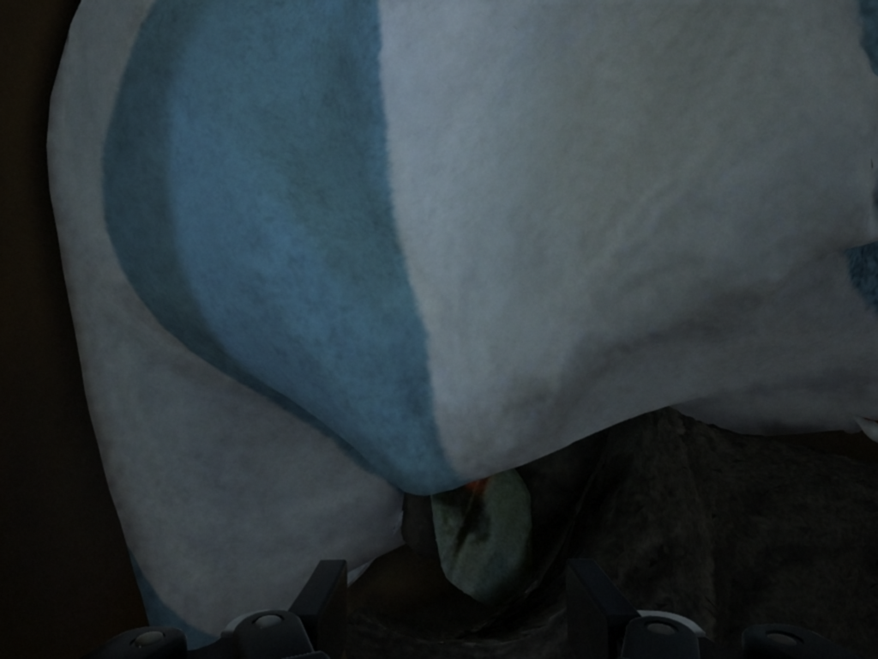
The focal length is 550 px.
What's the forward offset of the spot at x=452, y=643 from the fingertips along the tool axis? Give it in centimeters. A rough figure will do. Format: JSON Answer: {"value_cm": 4}
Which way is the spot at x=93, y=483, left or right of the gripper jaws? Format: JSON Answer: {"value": "left"}
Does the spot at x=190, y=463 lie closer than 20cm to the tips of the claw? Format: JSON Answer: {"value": true}
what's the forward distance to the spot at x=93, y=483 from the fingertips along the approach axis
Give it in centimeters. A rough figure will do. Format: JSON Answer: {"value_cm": 4}
